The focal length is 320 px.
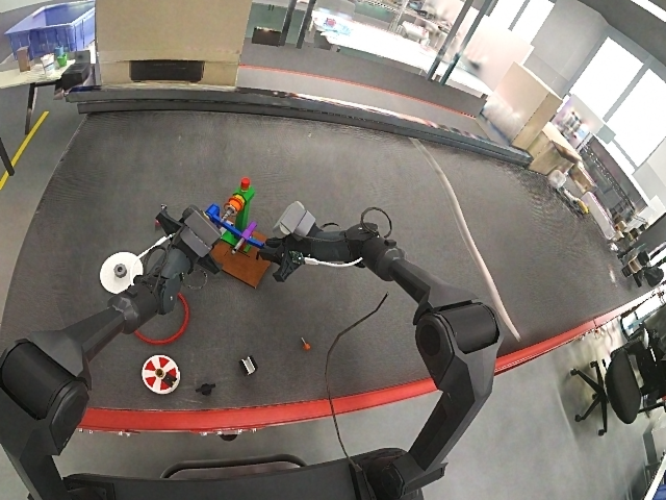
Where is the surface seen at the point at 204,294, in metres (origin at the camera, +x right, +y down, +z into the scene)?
(-0.272, 0.094, 0.630)

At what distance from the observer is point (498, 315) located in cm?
85.2

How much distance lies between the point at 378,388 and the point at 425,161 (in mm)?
896

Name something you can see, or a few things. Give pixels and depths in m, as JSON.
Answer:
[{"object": "red-and-white wheel", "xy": [164, 384], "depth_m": 0.484}, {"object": "long grey rail", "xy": [176, 92], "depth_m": 0.873}]

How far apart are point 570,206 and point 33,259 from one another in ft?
7.903

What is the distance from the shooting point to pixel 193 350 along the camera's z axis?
557 millimetres

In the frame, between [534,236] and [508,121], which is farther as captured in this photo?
[508,121]

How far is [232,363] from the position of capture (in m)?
0.570

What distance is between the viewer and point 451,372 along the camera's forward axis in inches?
12.32

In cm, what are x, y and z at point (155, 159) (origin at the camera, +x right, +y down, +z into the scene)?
(-50.8, -25.8, 78.7)

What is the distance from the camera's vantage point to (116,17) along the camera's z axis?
2.027ft

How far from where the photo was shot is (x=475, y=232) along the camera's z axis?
40.77 inches

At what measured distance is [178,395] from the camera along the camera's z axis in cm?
49.9

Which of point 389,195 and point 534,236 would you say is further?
point 534,236

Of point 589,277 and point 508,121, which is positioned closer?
point 589,277

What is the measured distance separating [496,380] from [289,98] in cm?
185.1

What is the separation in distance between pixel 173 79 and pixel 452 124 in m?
1.357

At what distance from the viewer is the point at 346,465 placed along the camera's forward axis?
21.23 inches
